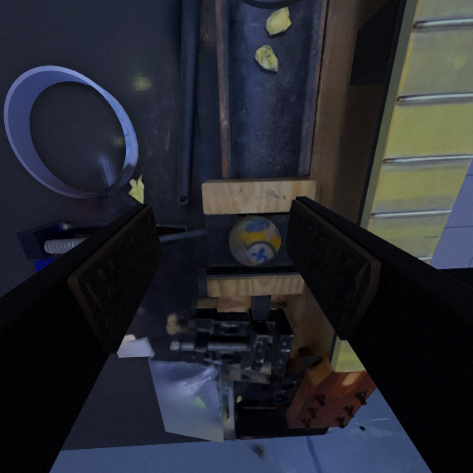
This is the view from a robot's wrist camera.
* **finger alignment to point (390,72):** 3 inches right, 3 inches up.
* **the dark flat bar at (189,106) lateral offset from the fingertips:** 1 inch left.
* **TCP lateral offset to the white tape ring at (43,79):** 6 inches left.
* **left-right and up-down from the tool axis to the wooden block at (292,282):** 2 inches right, 3 inches down.
